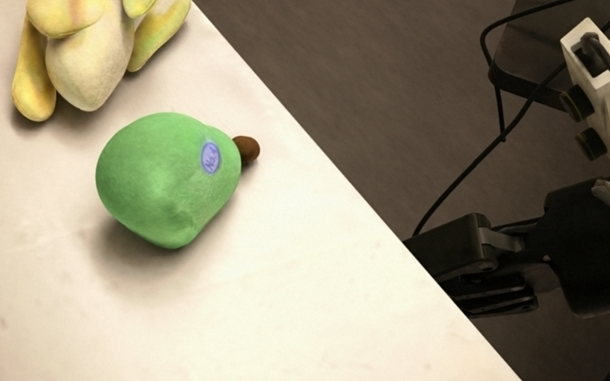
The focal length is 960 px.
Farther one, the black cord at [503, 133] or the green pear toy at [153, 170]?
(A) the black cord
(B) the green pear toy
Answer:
A
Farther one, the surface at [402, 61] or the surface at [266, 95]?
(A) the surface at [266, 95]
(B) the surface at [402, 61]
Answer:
B
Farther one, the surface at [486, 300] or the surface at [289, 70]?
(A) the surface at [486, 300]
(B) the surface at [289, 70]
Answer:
B
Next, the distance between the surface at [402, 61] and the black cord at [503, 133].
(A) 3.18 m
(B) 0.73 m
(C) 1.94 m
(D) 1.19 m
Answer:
D
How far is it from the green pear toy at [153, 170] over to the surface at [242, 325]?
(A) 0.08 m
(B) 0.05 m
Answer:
A
